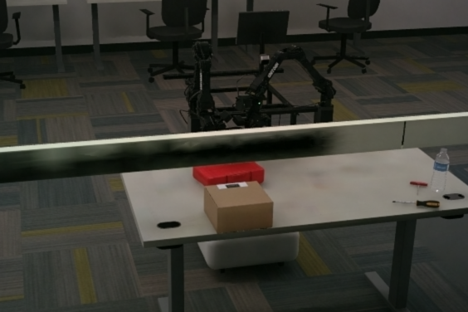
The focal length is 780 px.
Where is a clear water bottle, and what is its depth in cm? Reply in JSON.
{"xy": [441, 173], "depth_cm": 345.3}
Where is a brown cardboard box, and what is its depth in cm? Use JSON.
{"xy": [225, 211], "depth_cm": 308.5}
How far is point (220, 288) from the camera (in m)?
4.163
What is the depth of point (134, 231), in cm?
477.1
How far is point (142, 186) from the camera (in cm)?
354.0
